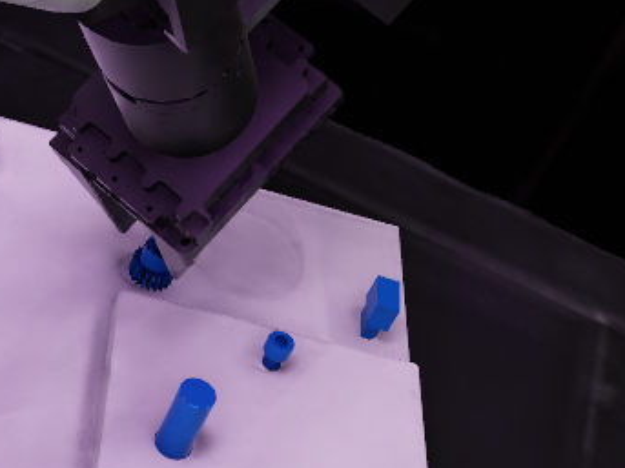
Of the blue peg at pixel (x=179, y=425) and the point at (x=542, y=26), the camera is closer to the blue peg at pixel (x=179, y=425).
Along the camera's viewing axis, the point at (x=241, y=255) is 69 centimeters out.
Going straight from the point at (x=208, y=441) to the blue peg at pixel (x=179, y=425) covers 3 centimeters.
